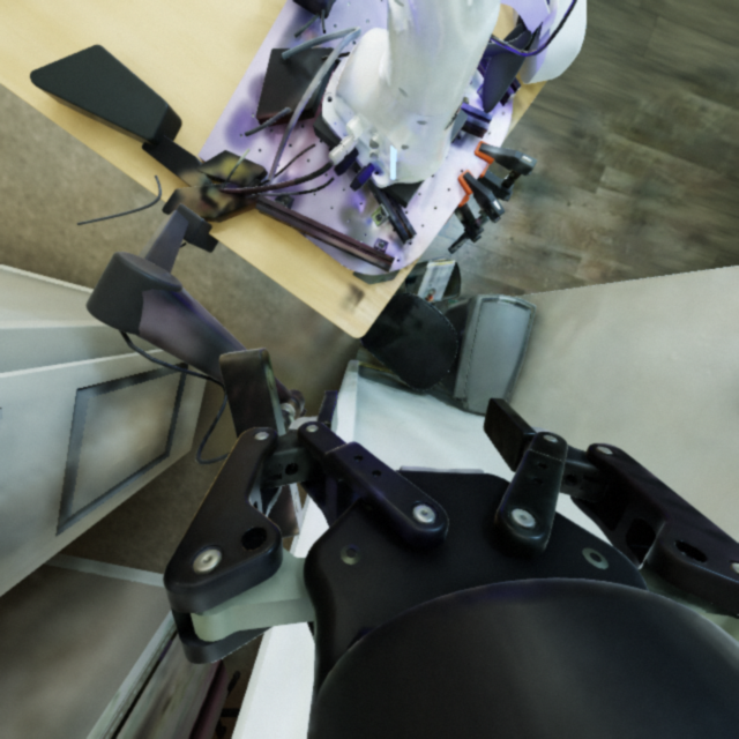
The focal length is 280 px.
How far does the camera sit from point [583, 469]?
About 10.9 cm

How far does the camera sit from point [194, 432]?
About 171.4 cm

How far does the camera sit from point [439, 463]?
About 60.8 cm

